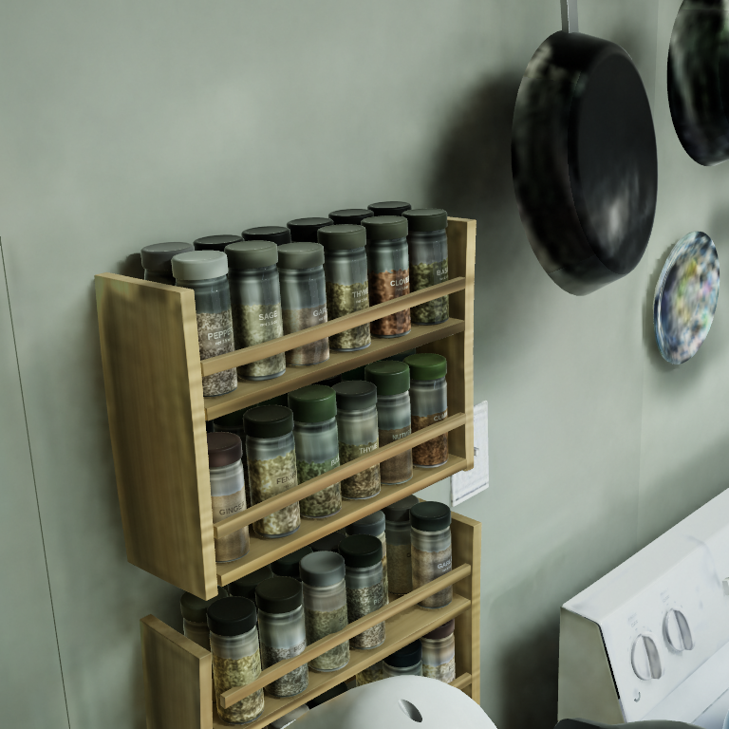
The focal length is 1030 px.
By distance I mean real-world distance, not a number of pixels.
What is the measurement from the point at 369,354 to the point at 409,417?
0.09 metres

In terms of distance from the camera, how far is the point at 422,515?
0.99 m

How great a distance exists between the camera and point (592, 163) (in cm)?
96.4

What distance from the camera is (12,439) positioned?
755 millimetres

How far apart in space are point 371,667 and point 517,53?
0.67 metres

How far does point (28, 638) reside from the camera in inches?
31.33

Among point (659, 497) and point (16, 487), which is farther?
point (659, 497)

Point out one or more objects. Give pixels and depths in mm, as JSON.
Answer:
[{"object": "hanging frying pan", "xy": [570, 185], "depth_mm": 937}, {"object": "spice rack jar", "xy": [287, 601], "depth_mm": 865}]

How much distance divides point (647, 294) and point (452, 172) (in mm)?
479

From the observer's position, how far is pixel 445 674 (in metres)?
1.04

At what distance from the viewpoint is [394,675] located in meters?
1.00

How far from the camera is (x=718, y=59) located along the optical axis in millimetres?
1085

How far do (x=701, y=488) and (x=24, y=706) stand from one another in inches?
47.28

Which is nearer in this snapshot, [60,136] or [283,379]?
[60,136]

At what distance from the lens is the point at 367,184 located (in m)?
0.98

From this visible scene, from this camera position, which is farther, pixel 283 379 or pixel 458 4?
pixel 458 4

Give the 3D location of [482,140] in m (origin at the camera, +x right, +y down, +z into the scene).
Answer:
(0.126, -0.238, 1.094)

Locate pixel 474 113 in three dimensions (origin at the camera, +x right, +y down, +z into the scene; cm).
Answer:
(11.5, -26.3, 107.5)
